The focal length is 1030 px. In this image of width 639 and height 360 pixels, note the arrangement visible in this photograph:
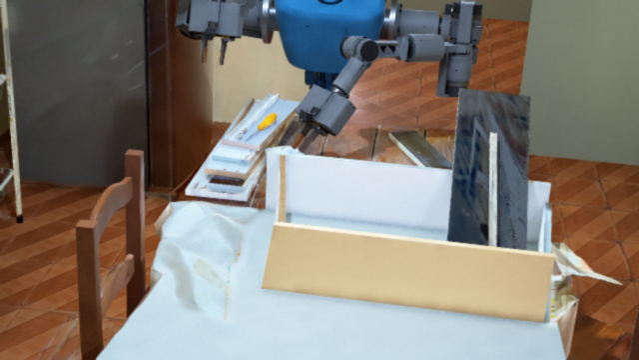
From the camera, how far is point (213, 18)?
2669mm

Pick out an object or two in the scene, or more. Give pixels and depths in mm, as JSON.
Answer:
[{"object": "flat panel", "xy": [479, 206], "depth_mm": 2192}]

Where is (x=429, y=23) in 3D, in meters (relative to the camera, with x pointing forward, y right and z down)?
(2.902, 0.311, -0.440)

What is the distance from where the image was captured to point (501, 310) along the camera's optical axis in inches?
79.22

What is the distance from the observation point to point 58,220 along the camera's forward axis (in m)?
4.062

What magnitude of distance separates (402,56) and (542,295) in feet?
2.818

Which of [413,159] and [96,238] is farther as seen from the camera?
[413,159]

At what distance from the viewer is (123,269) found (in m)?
2.115

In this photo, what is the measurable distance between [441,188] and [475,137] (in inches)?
5.46

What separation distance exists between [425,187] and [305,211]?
28.7 cm

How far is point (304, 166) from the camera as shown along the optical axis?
2.340m

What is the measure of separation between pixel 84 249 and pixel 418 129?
1.348m

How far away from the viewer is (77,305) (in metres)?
3.493

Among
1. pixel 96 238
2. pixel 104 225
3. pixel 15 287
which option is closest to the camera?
pixel 96 238

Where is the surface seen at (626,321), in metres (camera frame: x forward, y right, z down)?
(3.594, 1.071, 0.493)

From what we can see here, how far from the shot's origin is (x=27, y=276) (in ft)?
11.980

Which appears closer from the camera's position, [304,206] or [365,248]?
[365,248]

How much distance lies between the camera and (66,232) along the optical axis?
3.971 metres
